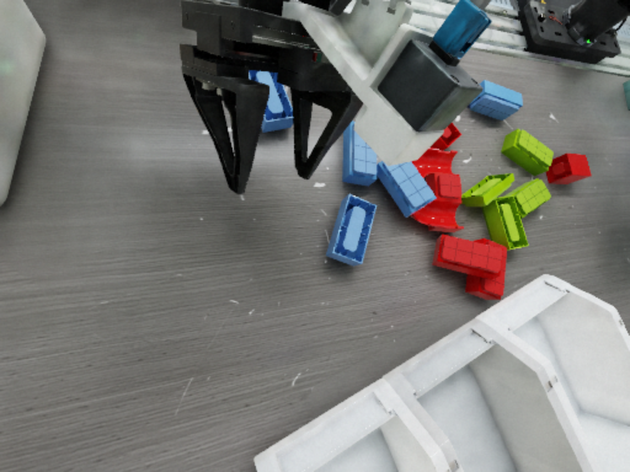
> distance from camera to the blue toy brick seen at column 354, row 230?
Close to 290 mm.
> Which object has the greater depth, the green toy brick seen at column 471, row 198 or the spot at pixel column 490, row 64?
My answer is the spot at pixel column 490, row 64.
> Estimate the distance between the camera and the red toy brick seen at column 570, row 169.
About 411 mm.
